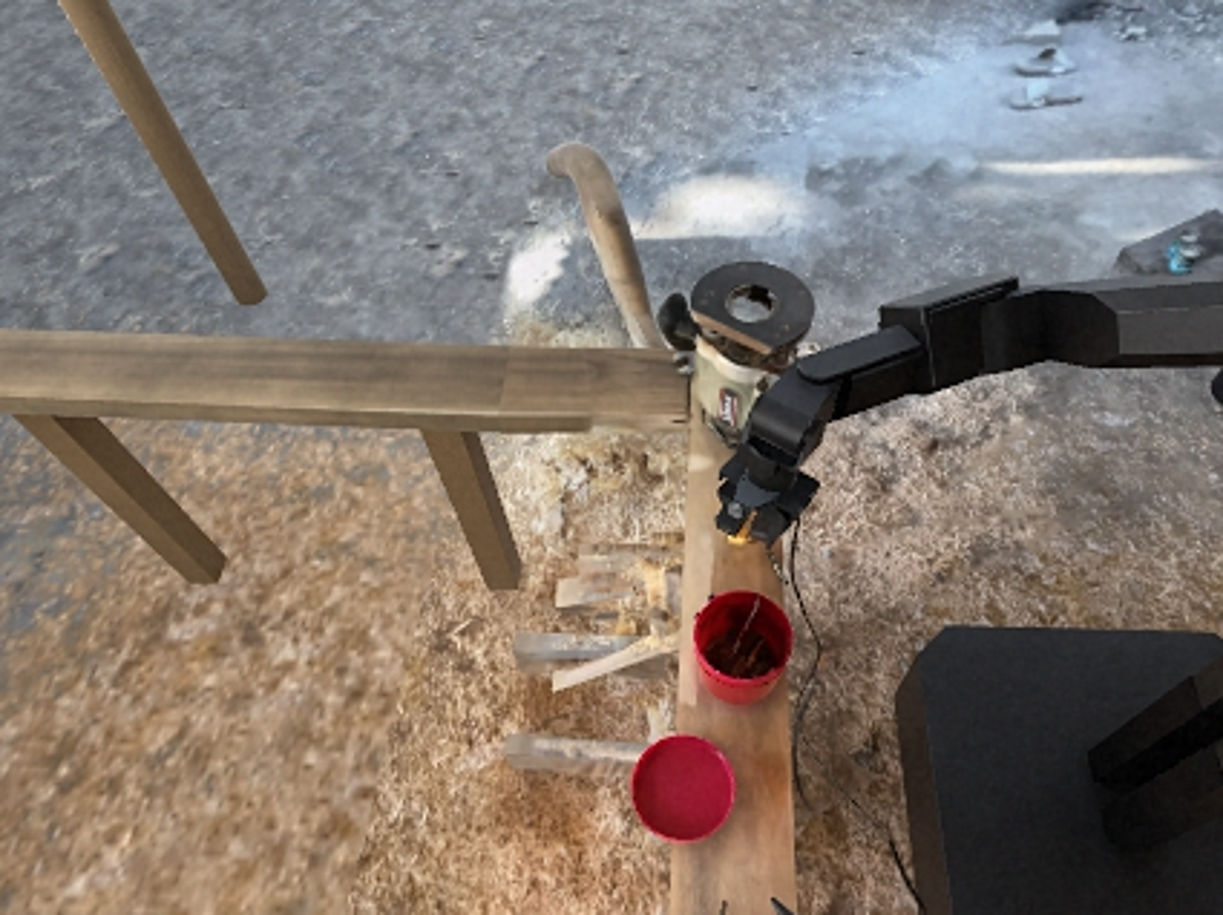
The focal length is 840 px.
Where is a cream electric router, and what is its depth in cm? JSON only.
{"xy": [723, 387], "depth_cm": 114.9}
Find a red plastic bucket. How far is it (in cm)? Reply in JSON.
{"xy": [735, 614], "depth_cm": 105.0}
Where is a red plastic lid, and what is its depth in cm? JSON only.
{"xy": [683, 769], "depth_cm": 98.5}
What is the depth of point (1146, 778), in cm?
136.4
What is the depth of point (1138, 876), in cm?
131.7
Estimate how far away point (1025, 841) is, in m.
1.349
